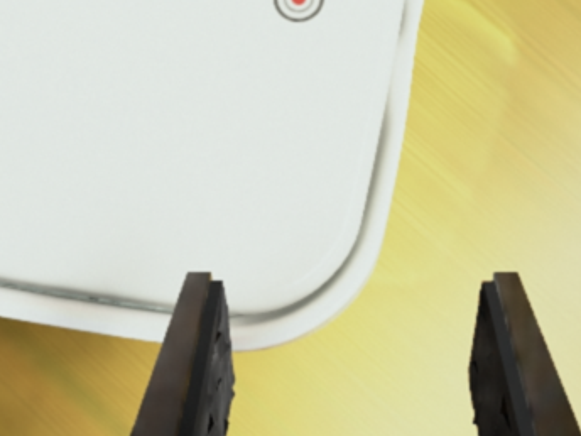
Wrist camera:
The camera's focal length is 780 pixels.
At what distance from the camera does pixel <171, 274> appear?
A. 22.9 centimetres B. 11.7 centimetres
A. 22.9 centimetres
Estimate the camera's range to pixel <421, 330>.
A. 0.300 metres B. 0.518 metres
B. 0.518 metres
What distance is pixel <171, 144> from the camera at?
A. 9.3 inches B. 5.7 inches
A. 9.3 inches
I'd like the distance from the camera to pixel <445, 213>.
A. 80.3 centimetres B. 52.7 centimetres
B. 52.7 centimetres
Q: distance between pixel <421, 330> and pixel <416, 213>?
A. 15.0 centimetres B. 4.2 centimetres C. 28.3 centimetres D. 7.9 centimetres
D. 7.9 centimetres
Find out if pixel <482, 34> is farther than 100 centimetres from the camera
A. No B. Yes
A. No
